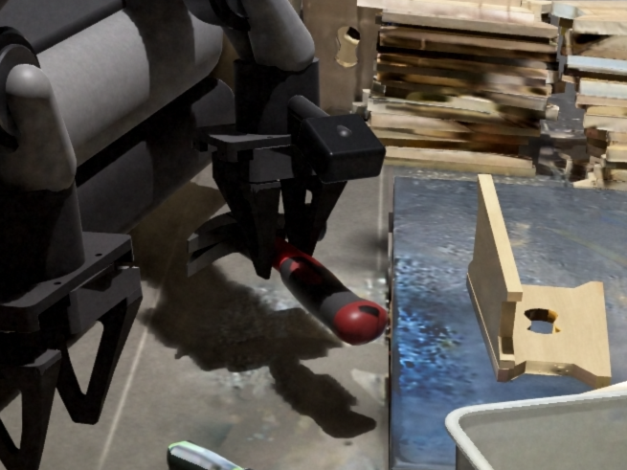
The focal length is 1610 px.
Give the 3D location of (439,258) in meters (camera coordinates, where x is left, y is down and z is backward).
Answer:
(-0.099, 0.019, -1.267)

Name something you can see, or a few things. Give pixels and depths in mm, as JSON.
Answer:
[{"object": "wooden panel", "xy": [436, 136], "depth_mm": 1505}, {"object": "tan keyhole panel", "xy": [588, 350], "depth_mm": 1105}]

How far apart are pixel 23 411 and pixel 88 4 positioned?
0.48 m

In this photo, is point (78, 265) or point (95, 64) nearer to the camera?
point (78, 265)

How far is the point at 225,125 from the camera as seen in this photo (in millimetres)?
1086

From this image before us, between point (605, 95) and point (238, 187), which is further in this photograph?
point (605, 95)

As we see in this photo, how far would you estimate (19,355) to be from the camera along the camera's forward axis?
765mm

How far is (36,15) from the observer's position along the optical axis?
3.749ft

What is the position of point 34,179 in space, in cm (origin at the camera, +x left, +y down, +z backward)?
(13.1, -2.6, -75.7)

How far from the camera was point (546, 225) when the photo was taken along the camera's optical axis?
1.35 metres

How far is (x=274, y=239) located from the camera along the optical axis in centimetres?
106.9

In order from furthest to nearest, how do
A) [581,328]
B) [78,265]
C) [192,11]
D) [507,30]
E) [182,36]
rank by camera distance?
[507,30] → [182,36] → [581,328] → [192,11] → [78,265]

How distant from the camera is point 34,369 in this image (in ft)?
2.47

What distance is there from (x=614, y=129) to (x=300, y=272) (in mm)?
513

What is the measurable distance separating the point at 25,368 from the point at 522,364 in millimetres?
430

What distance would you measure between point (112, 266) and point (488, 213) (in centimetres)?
39.7

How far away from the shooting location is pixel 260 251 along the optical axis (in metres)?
1.08

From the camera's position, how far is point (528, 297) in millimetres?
1183
